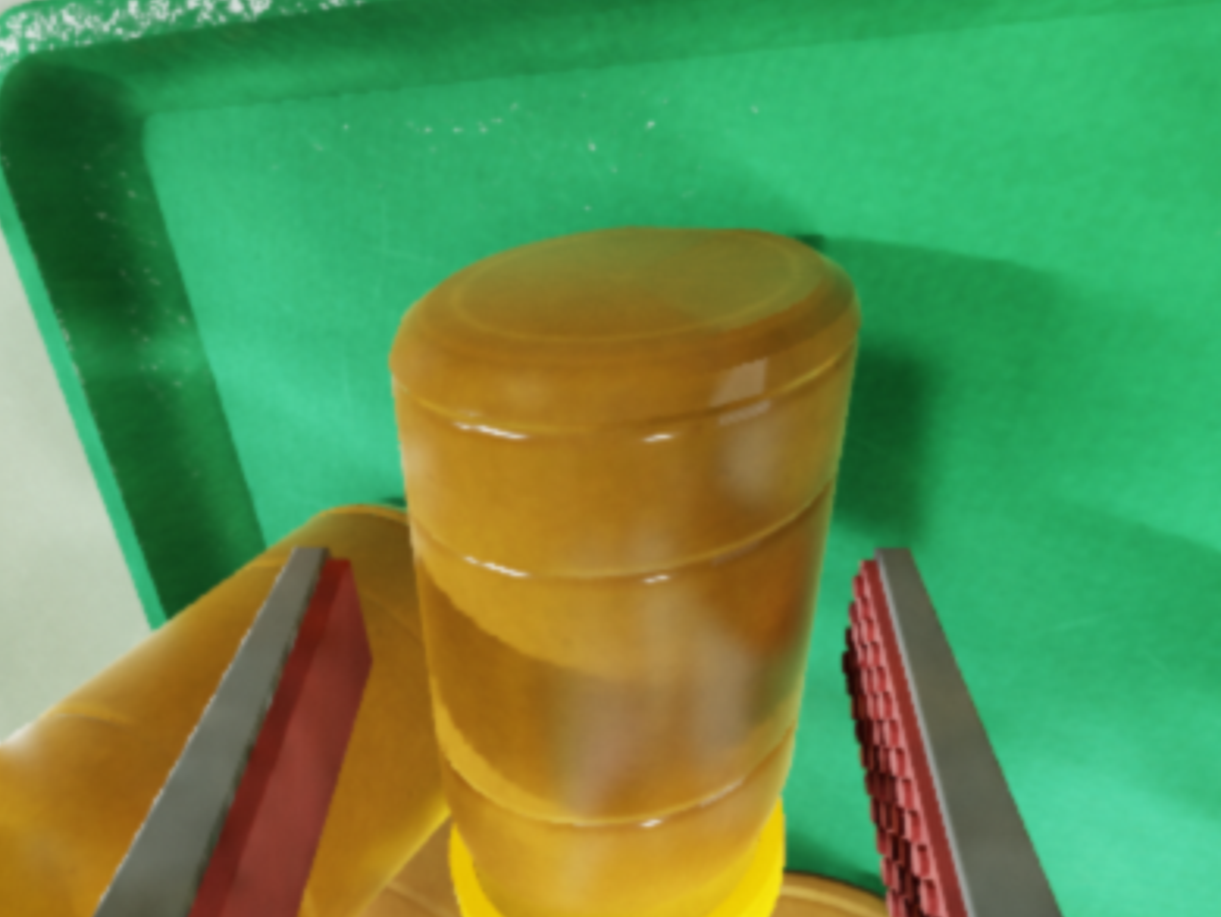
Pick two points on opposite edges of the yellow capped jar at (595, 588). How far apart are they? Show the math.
Actual size ≈ 5.5 cm
Opposite edges: (419, 588), (819, 588)
Apparent size = 819 − 419 = 400 px
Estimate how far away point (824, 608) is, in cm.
18.1
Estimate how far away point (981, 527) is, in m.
0.16
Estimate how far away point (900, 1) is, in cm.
13.1
